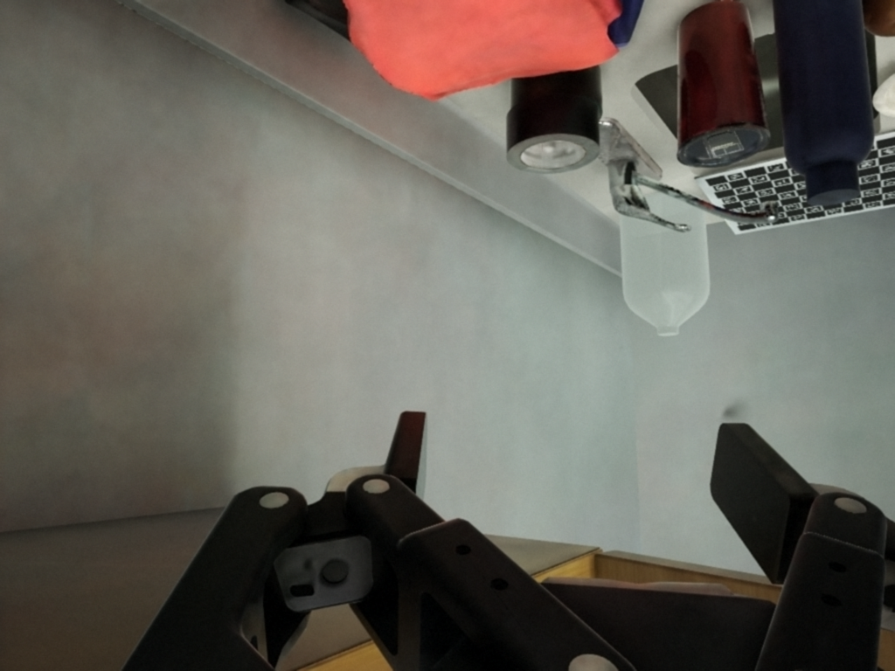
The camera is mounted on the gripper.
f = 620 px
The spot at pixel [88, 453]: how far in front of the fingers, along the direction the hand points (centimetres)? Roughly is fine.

23 cm.

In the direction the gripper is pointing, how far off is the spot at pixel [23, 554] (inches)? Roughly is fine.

4 in.

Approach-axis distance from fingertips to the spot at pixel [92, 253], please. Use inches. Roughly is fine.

11 in.

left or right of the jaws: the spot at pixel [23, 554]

Left.

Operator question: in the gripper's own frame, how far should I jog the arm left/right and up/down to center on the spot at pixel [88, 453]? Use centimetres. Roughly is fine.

29 cm to the left and 13 cm down.

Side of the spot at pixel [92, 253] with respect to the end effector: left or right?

Left.

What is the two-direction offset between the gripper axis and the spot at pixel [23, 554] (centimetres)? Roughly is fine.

26 cm to the left and 13 cm down.

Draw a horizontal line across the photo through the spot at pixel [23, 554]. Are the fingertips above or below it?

Above.

